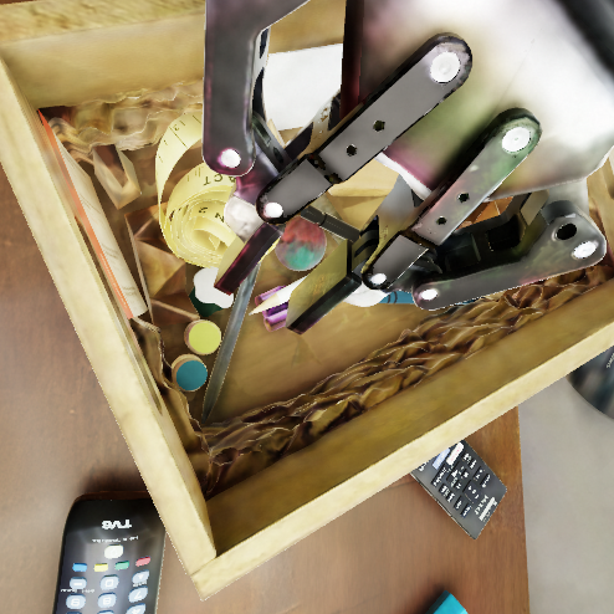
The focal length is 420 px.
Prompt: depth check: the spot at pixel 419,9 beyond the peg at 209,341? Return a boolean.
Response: false

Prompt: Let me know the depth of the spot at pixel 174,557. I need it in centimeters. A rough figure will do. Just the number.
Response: 25

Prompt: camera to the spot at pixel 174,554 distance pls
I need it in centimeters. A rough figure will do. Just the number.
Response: 25

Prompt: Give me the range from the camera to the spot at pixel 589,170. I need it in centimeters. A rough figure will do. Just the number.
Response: 11

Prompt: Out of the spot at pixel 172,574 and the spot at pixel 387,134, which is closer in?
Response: spot at pixel 387,134

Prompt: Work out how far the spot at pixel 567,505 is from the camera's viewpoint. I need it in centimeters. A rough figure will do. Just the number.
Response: 44

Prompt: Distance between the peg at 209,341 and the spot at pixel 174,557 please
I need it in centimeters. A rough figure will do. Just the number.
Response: 13

